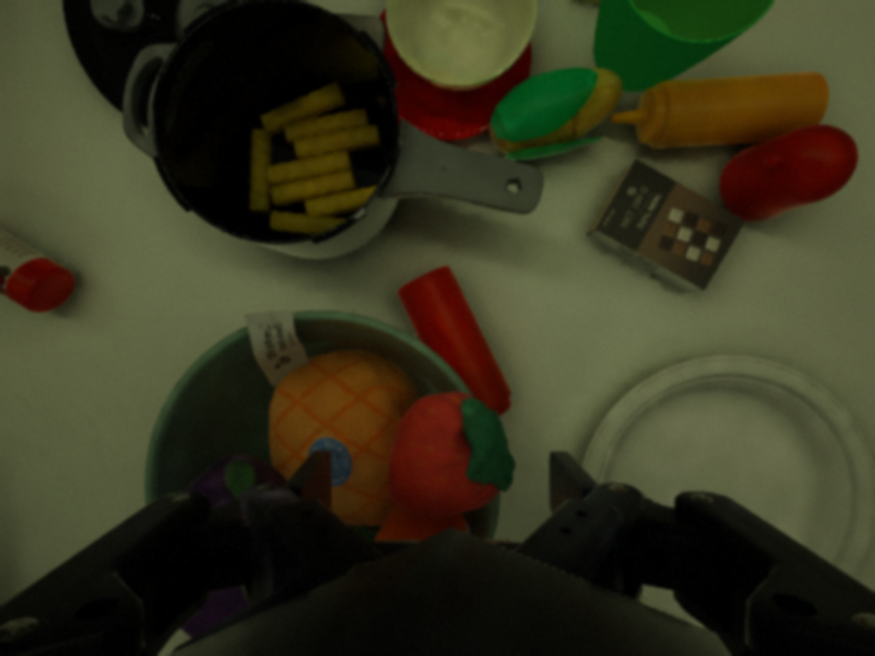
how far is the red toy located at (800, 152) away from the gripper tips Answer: 23.9 centimeters.
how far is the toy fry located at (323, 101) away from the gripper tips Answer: 22.9 centimeters.
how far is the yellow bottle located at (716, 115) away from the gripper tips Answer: 24.5 centimeters.
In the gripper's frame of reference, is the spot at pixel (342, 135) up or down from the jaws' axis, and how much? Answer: 16.8 centimeters up.
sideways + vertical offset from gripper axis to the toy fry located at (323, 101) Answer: 6.9 centimeters left, 18.7 centimeters up.
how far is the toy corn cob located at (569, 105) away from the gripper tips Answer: 20.3 centimeters.
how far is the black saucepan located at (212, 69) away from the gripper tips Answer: 22.9 centimeters.
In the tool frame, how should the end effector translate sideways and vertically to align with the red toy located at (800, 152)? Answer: 18.2 centimeters right, 14.0 centimeters up.
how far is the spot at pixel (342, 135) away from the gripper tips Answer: 21.4 centimeters.
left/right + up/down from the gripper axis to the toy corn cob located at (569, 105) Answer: 7.0 centimeters right, 17.2 centimeters up.
